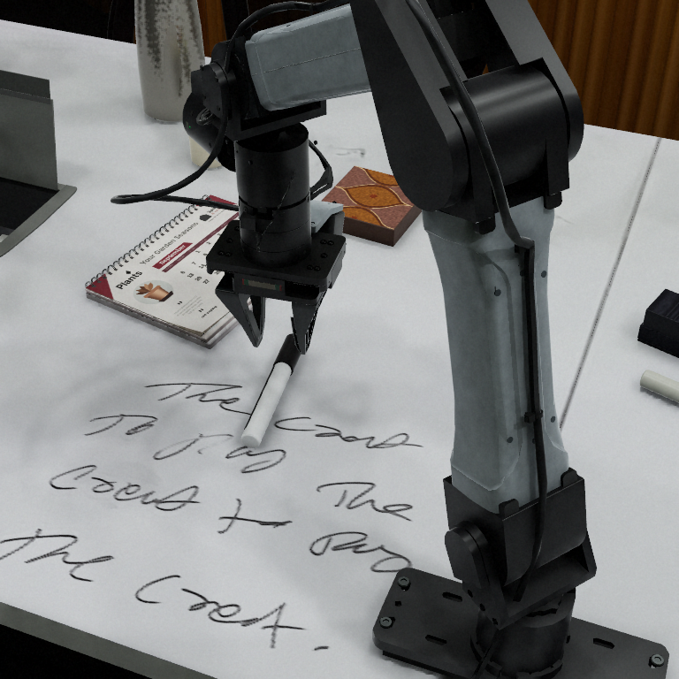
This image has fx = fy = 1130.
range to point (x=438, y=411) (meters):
1.011
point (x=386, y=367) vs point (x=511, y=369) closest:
point (x=511, y=369)
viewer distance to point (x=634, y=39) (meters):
2.228
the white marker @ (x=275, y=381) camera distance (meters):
1.013
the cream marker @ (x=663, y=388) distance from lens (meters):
1.017
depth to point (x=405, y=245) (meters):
1.216
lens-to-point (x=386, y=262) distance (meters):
1.191
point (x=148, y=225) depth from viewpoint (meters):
1.243
